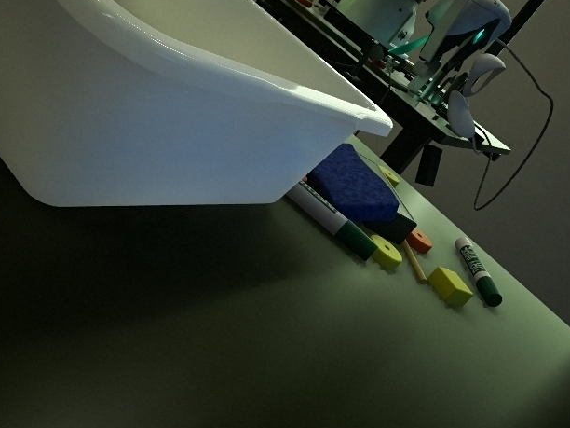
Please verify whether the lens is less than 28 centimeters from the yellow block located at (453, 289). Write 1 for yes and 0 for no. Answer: 0
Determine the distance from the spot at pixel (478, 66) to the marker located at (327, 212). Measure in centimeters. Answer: roughly 62.0 centimeters
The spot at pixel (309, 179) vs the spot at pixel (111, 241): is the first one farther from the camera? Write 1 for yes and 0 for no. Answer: 1
